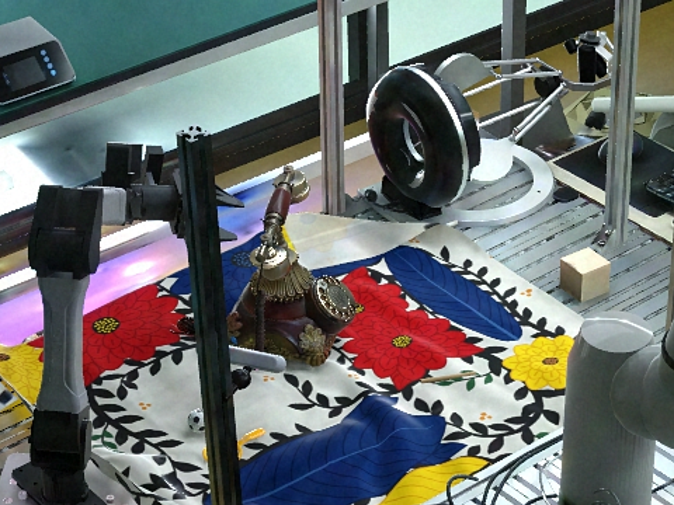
The large wooden block is approximately 0.10 m in width.
